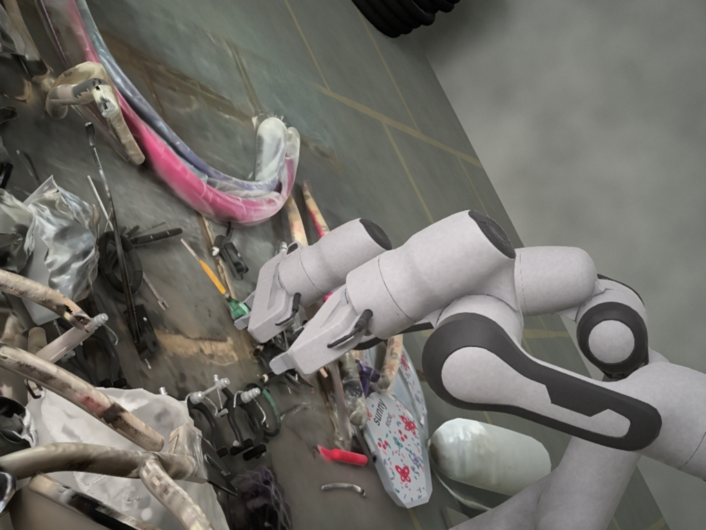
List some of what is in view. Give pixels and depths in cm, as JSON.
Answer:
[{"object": "black tube", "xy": [163, 234], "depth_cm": 179.3}, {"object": "pale grey roll", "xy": [485, 468], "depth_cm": 230.7}, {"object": "green yellow screwdriver", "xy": [234, 304], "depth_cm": 183.4}, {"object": "black horseshoe-shaped clamp", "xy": [193, 404], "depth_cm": 159.4}, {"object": "bent tan tube", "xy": [88, 88], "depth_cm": 144.9}]

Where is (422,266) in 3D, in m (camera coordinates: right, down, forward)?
(0.075, 0.002, 1.173)

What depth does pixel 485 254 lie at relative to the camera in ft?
3.79

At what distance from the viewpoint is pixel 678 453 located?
1165 mm

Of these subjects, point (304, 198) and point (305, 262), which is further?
point (304, 198)

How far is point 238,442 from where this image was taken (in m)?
1.66

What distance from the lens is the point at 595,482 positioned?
169.8 centimetres

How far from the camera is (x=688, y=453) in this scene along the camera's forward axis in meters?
1.16

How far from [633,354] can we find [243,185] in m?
0.85

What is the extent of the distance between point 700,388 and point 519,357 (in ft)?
0.71

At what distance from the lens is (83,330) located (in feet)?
4.31

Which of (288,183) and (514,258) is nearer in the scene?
(514,258)

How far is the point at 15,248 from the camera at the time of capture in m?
1.38

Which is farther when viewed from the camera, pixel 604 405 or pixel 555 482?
pixel 555 482

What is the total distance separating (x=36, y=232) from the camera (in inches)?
55.30

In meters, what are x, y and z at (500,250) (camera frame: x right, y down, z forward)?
(0.158, -0.015, 1.158)

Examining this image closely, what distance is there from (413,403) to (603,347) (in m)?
0.79

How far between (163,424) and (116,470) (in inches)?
8.26
